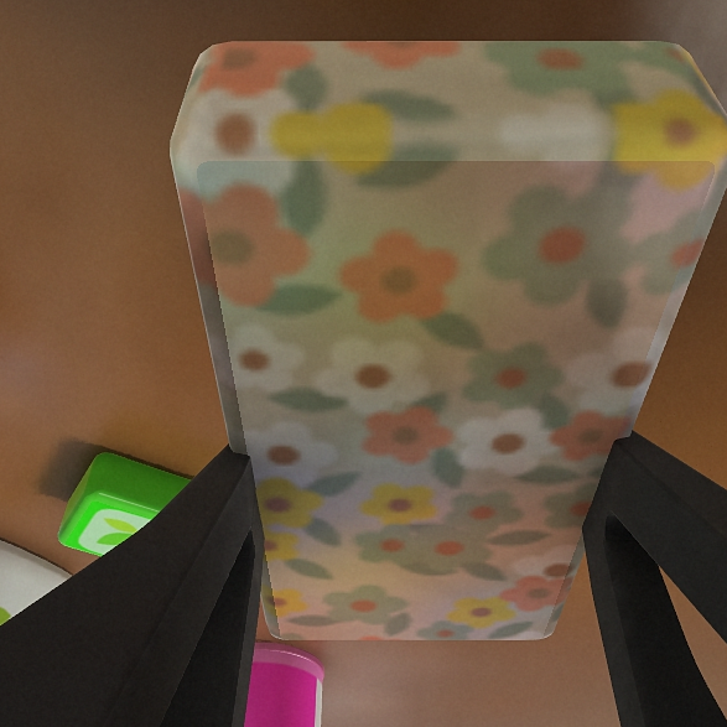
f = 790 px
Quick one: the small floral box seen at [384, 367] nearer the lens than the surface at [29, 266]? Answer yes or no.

Yes.

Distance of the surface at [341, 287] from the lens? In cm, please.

8.4

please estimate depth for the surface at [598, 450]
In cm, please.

10.4

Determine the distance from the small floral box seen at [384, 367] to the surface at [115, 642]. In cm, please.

4.3

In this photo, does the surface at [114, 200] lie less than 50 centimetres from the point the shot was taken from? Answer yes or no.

Yes.

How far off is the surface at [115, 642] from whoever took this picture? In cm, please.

6.3

